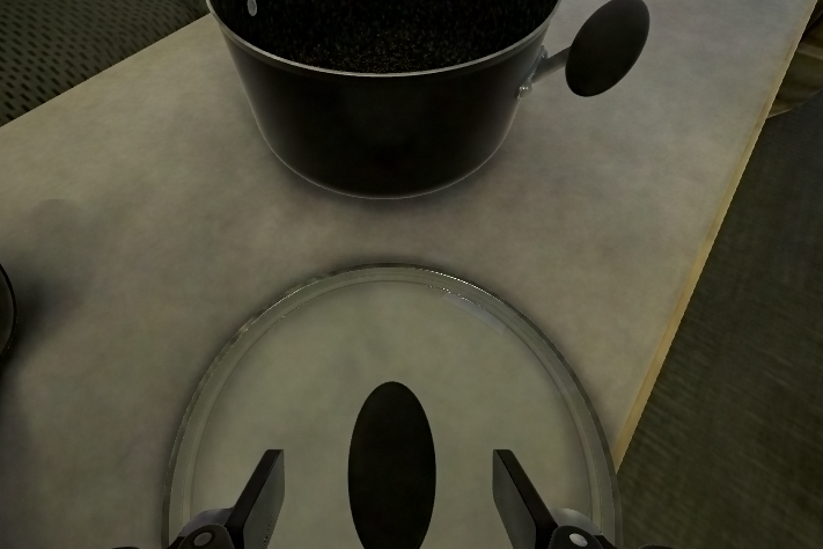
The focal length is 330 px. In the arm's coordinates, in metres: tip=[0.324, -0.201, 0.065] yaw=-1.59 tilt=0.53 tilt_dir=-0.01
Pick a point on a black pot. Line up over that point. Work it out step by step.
Black pot: pixel (388, 26)
Going straight down, the gripper lands at: (388, 453)
Gap right in the image ≈ 0.003 m
Gap up in the image ≈ 0.388 m
Image right, in the arm's axes = (cos(yaw), sin(yaw)) = (cos(-1.59), sin(-1.59)) = (-0.019, -1.000)
Image up, in the arm's axes = (-sin(yaw), cos(yaw)) = (1.000, -0.019)
Move = gap right * image right + gap up * image up = 0.003 * (-0.019, -1.000) + 0.388 * (1.000, -0.019) = (0.388, -0.010) m
Goal = tip + move = (0.324, -0.201) + (0.388, -0.010) = (0.712, -0.211) m
Length of the move = sqrt(0.388^2 + (-0.010)^2) = 0.388 m
Lined up before the move (within 0.02 m)? 0.388 >= 0.02, so no
